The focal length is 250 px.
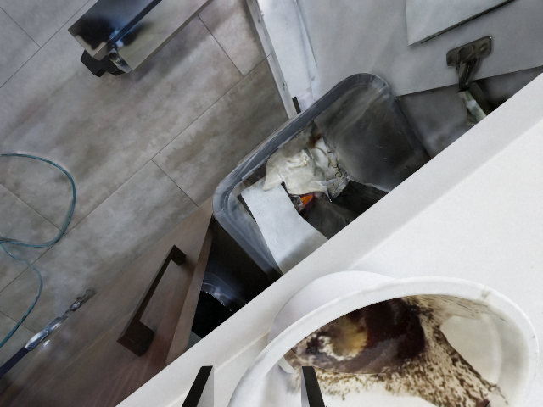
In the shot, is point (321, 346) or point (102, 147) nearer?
point (321, 346)

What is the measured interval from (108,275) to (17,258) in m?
0.328

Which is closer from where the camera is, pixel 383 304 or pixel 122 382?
pixel 383 304

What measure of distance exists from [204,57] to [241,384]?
98.6cm

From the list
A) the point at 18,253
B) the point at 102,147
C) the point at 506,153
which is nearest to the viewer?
the point at 506,153

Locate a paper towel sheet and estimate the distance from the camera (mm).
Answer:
(284, 253), 575 mm

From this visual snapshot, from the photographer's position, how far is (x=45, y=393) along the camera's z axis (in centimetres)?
40.2

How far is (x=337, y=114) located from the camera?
53.4 centimetres

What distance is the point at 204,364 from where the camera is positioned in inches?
6.93

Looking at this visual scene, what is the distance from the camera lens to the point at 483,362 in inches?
5.29

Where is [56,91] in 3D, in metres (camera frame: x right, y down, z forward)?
(-0.730, -0.381, 0.832)

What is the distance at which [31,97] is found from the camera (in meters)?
0.829

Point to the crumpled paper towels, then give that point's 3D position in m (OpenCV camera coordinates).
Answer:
(299, 170), at (0.069, -0.082, 0.612)

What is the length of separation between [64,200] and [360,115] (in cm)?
107.6

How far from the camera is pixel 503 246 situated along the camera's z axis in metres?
0.165

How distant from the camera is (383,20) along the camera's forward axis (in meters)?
0.415

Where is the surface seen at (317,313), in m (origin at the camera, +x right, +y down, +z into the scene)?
(0.017, 0.041, 0.091)

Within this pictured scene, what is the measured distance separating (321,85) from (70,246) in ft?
3.703

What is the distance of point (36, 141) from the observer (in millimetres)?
867
